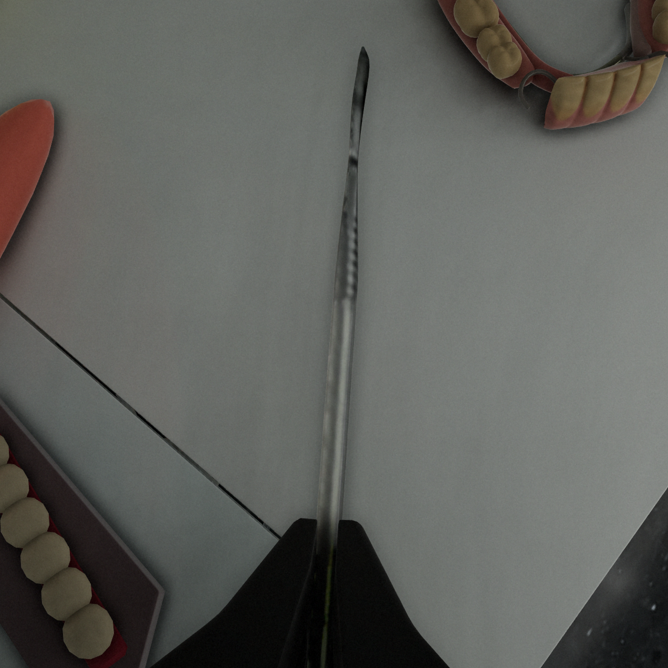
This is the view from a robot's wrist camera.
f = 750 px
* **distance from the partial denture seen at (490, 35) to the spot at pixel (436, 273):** 0.052 m
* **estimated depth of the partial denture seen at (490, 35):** 0.159 m
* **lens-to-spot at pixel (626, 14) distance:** 0.177 m
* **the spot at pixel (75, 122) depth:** 0.171 m
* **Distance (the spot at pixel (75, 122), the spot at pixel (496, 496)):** 0.123 m
